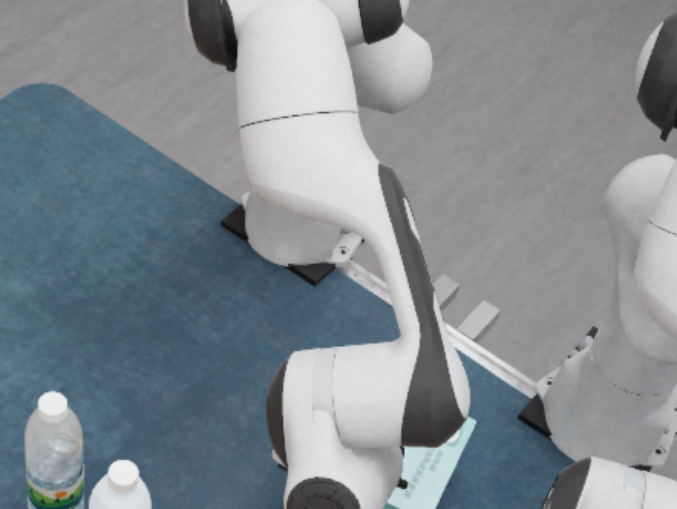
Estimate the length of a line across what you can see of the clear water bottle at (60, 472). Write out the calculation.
Real size ≈ 6.4 cm
Edges: (26, 474), (84, 471)
Size in the image = √((84 - 26)² + (474 - 471)²) = 58 px
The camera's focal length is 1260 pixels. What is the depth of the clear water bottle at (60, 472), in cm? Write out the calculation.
Distance = focal length × real size / size in the image = 1260 × 6.4 / 58 = 139.0 cm
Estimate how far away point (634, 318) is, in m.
1.435
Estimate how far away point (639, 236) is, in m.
1.374
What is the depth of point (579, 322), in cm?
274.9
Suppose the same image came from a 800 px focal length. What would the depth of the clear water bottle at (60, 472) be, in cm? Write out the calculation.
Distance = focal length × real size / size in the image = 800 × 6.4 / 58 = 88.3 cm
